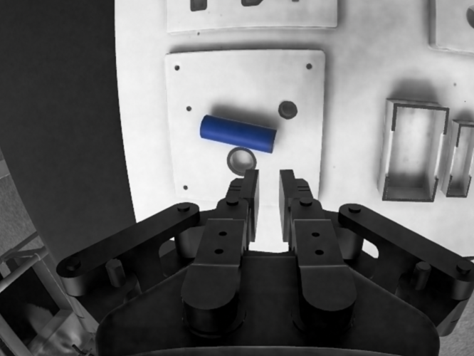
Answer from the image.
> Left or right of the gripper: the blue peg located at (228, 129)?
Left
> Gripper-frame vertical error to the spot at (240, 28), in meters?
0.09m up
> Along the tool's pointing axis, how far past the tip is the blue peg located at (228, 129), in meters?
0.04m
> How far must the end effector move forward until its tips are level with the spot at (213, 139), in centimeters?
5cm
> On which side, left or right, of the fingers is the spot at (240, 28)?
Left
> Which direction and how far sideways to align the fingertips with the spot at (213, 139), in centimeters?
4cm to the left
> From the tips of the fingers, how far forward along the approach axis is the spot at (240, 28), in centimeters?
7cm
